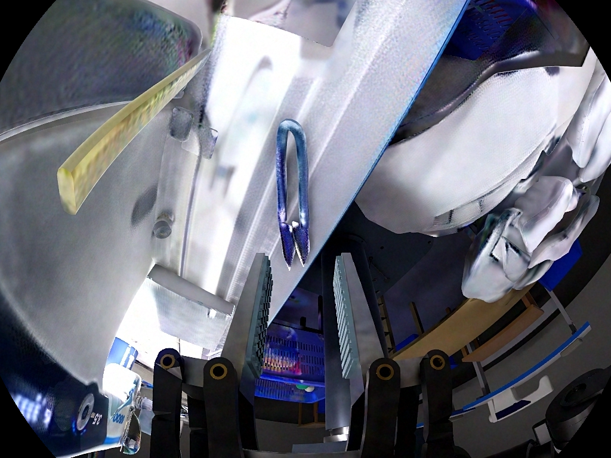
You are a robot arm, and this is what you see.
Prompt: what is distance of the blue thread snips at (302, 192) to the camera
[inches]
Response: 6.4 inches

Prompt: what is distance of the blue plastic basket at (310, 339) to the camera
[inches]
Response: 41.3 inches

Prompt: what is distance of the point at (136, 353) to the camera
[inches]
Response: 15.4 inches

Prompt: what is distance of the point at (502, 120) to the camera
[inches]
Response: 8.3 inches

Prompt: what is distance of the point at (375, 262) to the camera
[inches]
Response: 33.3 inches

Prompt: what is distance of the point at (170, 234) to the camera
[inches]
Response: 7.7 inches

